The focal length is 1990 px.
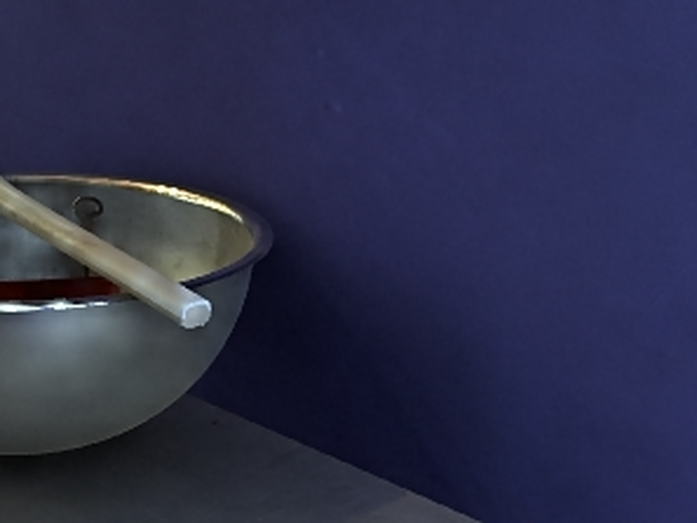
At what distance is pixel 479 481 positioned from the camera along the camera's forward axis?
2.448 feet

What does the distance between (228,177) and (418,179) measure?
0.375 feet

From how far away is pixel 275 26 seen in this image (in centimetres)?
79.0

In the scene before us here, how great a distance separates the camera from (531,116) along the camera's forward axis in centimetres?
69.5

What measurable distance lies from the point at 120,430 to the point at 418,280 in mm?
126

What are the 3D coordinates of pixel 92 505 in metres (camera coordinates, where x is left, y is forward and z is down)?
(0.091, 0.702, 0.086)

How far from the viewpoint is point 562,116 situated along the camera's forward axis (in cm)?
68.5

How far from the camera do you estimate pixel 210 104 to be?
829 mm

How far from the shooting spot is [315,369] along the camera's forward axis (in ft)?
2.649

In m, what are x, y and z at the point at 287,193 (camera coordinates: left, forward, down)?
(0.025, 0.802, -0.027)

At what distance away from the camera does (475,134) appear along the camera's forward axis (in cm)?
71.7

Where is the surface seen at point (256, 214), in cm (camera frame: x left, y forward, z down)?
(3.7, 79.8, -1.9)

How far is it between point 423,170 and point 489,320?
2.43 inches

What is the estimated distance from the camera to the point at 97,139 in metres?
0.895

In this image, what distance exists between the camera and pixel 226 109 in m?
0.822
